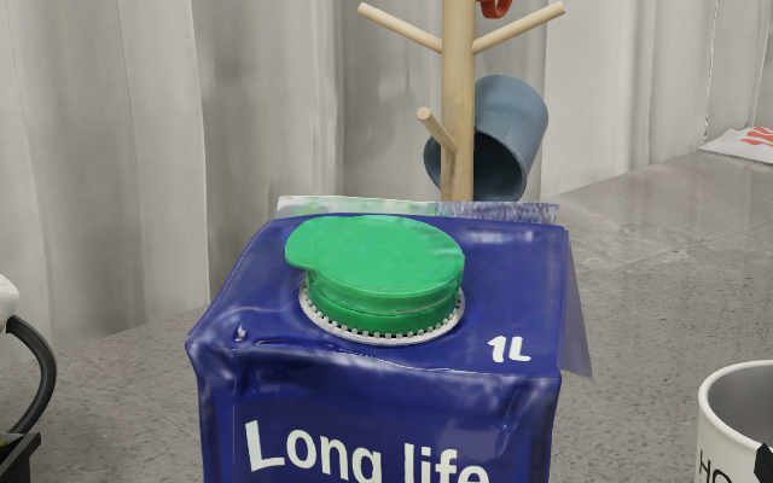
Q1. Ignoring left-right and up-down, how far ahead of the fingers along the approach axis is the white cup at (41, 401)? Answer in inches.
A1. The white cup at (41, 401) is 9.9 in ahead.

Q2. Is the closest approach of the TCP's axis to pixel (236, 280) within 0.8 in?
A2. No.

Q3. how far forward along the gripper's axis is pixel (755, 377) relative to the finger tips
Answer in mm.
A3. Something like 225 mm.

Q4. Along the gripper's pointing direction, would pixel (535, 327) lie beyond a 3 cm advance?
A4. Yes.

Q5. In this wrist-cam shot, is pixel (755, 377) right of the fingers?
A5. Yes.

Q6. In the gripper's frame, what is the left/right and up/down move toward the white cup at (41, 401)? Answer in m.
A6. You'd move 0.160 m left and 0.123 m down.

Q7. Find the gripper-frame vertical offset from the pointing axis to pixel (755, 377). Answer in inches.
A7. You'd move 3.8 in down.

